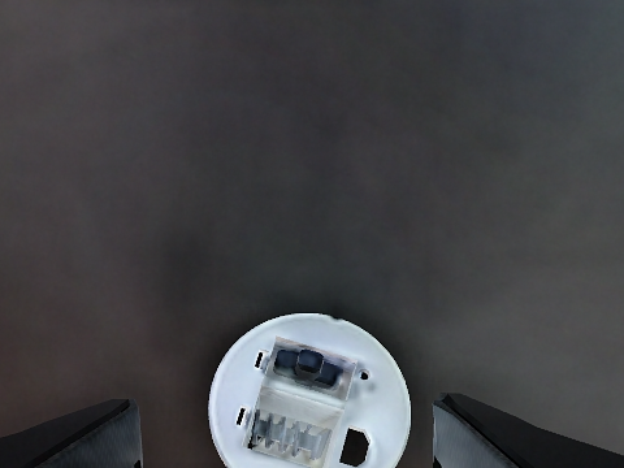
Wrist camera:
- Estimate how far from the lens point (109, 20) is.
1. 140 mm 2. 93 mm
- 1. 140 mm
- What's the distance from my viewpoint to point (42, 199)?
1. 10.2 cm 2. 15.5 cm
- 2. 15.5 cm
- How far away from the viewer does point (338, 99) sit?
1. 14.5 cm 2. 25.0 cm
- 1. 14.5 cm
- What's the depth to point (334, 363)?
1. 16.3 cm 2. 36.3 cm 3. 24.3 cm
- 1. 16.3 cm
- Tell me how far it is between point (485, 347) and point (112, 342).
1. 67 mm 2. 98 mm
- 1. 67 mm
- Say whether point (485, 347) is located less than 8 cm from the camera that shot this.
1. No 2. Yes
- 1. No
